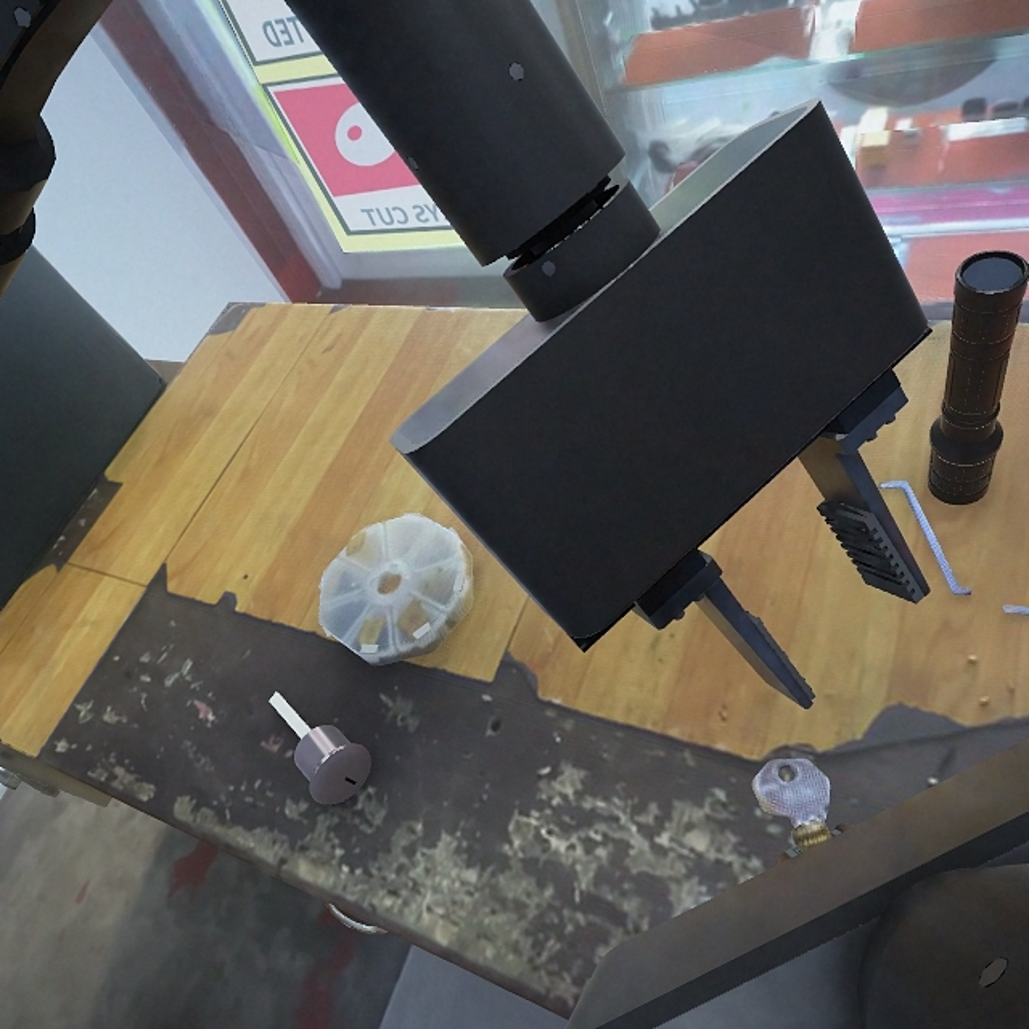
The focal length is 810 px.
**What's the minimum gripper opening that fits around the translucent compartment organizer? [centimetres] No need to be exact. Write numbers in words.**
ten centimetres

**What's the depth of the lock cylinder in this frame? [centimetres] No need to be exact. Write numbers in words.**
forty-four centimetres

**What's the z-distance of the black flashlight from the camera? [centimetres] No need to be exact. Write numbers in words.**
thirty-three centimetres

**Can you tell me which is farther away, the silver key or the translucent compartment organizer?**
the translucent compartment organizer

